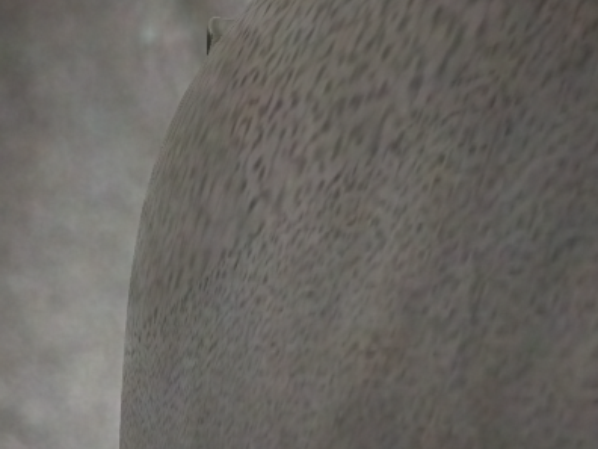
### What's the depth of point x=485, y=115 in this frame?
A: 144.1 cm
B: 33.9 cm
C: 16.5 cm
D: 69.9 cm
C

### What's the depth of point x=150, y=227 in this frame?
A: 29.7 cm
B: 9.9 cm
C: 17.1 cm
A

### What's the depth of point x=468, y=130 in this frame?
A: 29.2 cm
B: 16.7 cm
B

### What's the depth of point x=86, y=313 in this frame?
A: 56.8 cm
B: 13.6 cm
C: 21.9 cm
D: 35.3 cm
A

